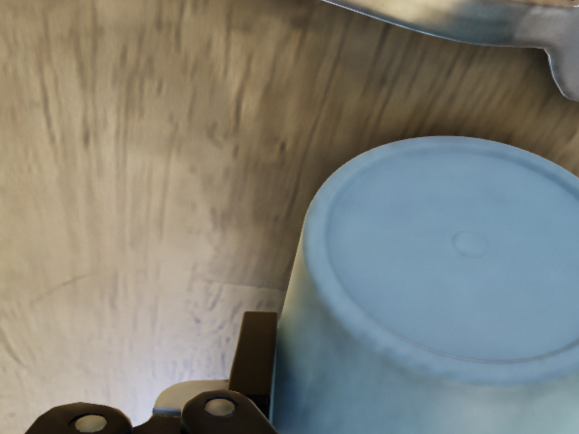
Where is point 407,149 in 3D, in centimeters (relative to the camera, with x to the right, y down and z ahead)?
(2.2, -1.2, 14.6)

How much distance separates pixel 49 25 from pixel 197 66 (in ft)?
0.085

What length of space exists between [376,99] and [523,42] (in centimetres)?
3.0

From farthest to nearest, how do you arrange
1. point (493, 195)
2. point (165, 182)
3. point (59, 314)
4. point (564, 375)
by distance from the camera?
point (59, 314)
point (165, 182)
point (493, 195)
point (564, 375)

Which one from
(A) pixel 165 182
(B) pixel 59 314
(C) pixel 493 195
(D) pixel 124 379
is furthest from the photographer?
(D) pixel 124 379

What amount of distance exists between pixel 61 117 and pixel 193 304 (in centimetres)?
6.9

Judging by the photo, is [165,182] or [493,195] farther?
[165,182]

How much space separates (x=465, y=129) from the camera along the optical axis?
155mm

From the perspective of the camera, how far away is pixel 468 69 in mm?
143

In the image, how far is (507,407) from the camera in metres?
0.113

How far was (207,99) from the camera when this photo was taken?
0.148m

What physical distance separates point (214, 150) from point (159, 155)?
0.038ft

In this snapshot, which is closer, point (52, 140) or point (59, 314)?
point (52, 140)

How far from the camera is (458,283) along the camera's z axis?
12.4cm

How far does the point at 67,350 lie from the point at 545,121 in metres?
0.144

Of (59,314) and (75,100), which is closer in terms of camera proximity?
(75,100)

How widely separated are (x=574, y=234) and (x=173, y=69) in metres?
0.076

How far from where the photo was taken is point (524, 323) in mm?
119

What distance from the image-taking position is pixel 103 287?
197 mm

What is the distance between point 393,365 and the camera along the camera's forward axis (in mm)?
114

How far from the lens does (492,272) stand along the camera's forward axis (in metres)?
0.126

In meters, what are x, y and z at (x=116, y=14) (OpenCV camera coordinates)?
(-0.029, -0.034, 0.134)

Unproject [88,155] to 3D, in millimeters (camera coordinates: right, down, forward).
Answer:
(-41, -12, 160)
